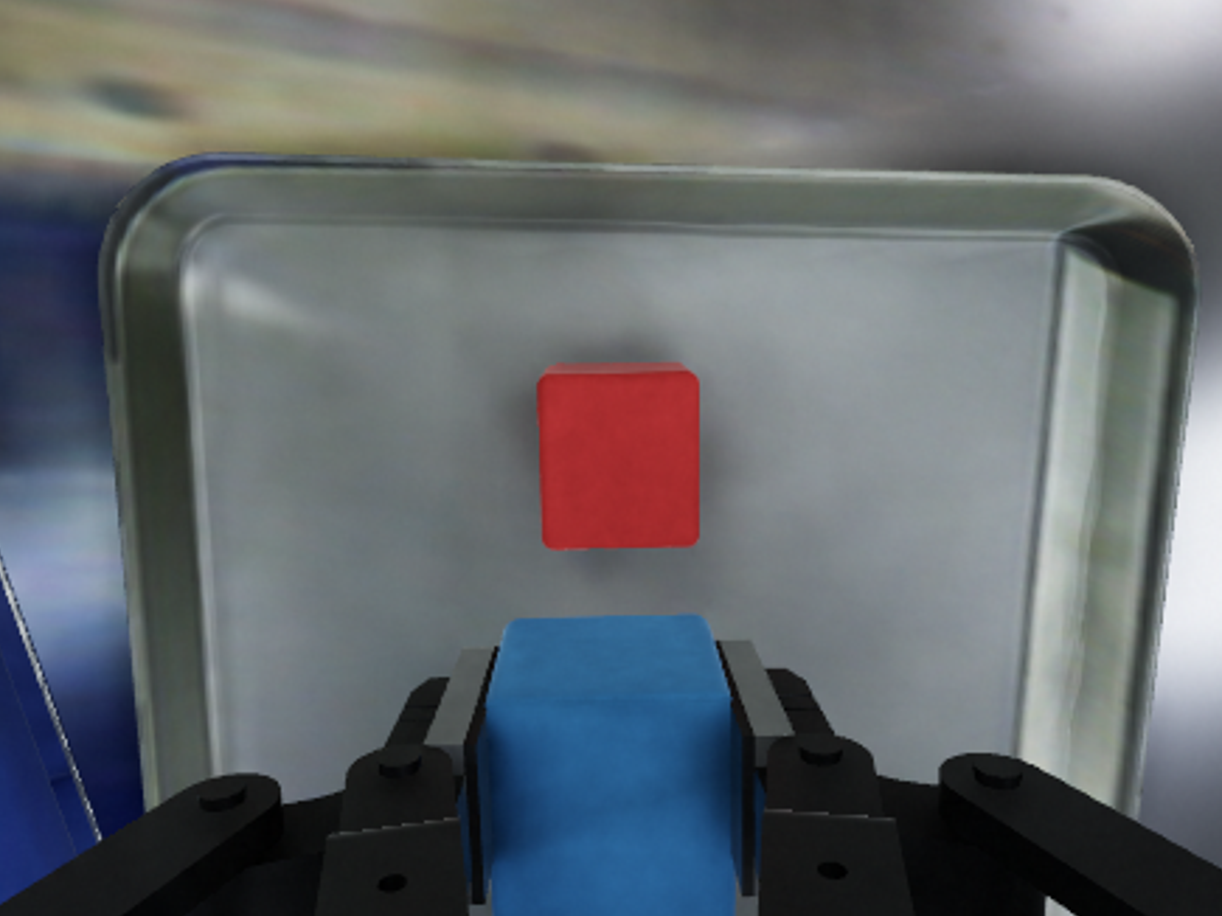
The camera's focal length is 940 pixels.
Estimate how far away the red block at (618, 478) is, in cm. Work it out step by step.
Physical size ≈ 4.2 cm
Opposite edges: (618, 362), (618, 547)
Apparent size = 547 − 362 = 185 px
Distance from the camera = focal length × physical size / apparent size = 940 × 4.2 / 185 = 21.3 cm
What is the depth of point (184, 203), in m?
0.23
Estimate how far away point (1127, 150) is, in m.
0.24
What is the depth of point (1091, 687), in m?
0.26
